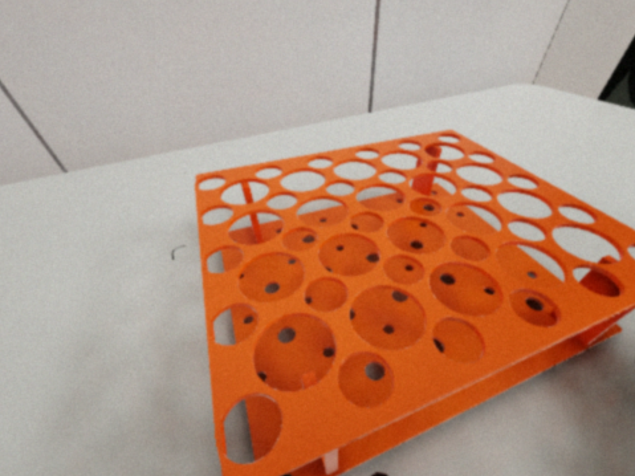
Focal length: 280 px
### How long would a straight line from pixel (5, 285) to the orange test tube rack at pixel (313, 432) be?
0.248 m

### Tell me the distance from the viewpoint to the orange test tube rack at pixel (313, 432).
0.075 m

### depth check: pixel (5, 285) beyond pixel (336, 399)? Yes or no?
yes

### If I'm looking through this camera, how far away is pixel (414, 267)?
0.186 m

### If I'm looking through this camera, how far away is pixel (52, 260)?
0.223 m

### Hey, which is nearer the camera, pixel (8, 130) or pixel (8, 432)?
pixel (8, 432)

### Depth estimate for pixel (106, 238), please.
0.240 m

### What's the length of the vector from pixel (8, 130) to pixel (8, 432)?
0.319 m

